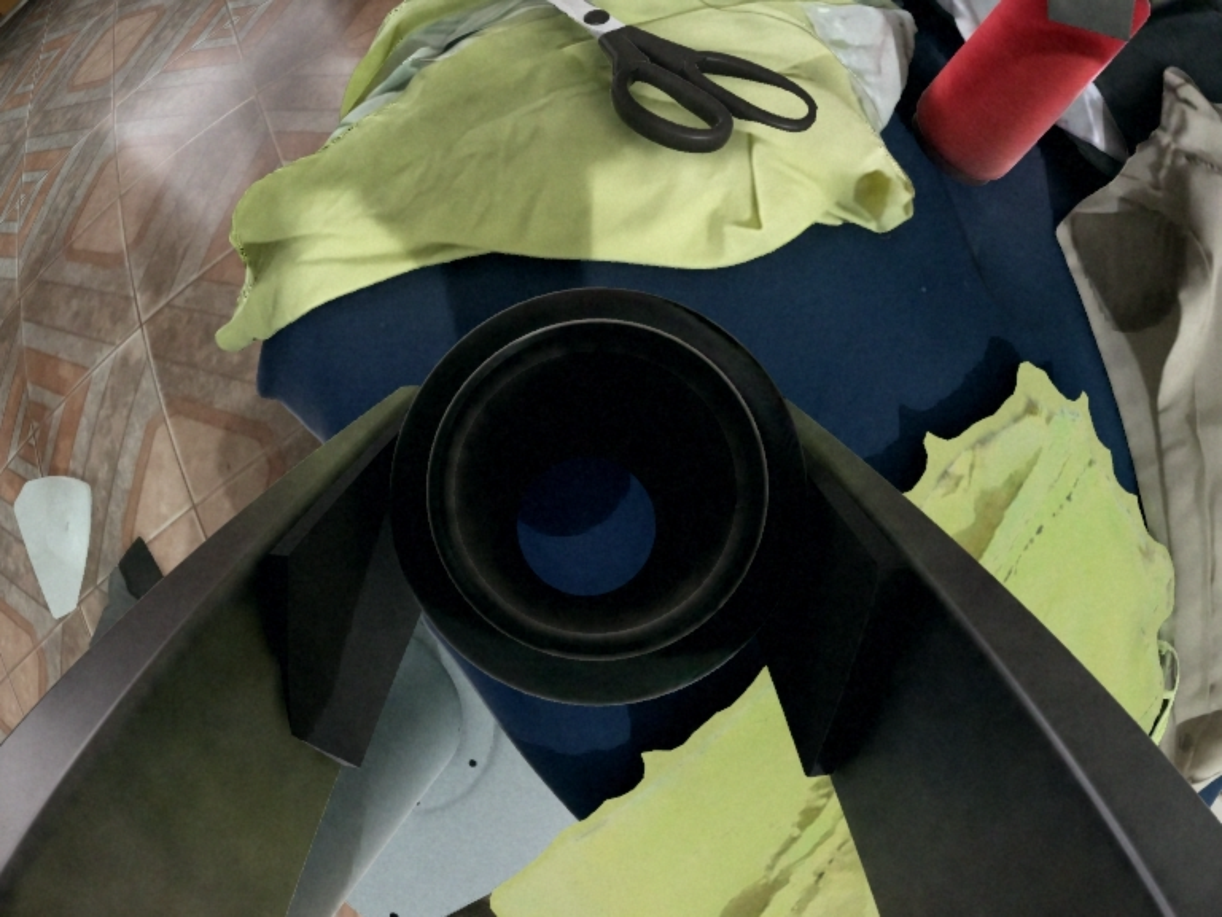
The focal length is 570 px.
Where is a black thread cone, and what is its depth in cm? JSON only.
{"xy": [677, 430], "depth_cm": 8.4}
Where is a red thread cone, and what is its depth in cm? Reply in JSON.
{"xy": [984, 91], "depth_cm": 16.6}
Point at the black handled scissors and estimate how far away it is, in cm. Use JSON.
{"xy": [716, 110], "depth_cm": 18.3}
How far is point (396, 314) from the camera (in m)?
0.199
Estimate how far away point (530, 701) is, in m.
0.190
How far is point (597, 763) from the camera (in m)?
0.184
